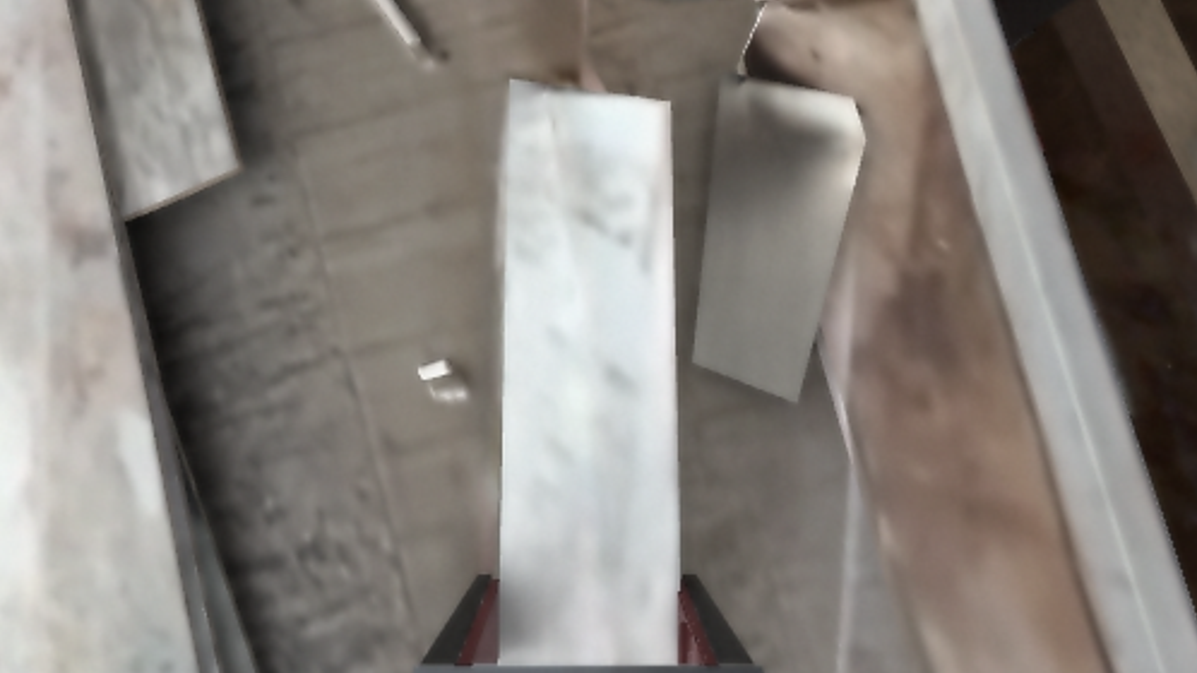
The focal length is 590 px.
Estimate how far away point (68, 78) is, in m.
0.200
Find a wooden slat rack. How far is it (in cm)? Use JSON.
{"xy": [1176, 118], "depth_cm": 85.6}
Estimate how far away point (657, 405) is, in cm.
16.9
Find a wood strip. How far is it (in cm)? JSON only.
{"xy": [15, 109], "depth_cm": 19.8}
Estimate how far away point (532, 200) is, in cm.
17.5
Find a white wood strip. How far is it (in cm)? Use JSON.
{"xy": [621, 522], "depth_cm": 16.9}
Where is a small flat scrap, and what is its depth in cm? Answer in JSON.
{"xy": [779, 294], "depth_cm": 20.0}
